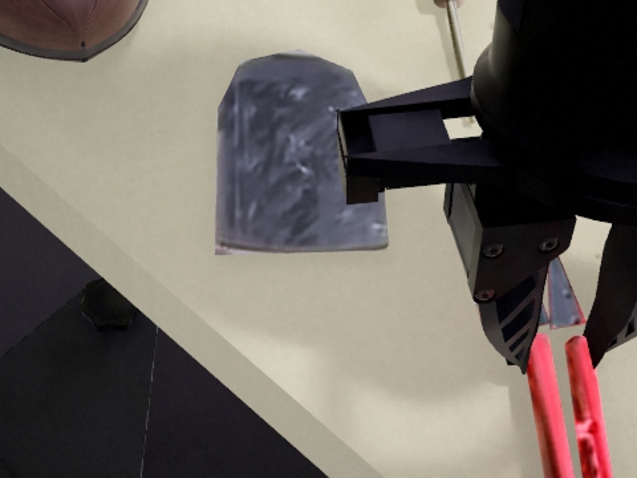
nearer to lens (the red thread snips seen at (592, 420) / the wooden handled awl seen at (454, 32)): red thread snips
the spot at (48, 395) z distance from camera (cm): 83
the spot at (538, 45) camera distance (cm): 17
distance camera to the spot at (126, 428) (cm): 82
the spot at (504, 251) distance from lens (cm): 21
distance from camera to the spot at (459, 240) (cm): 23
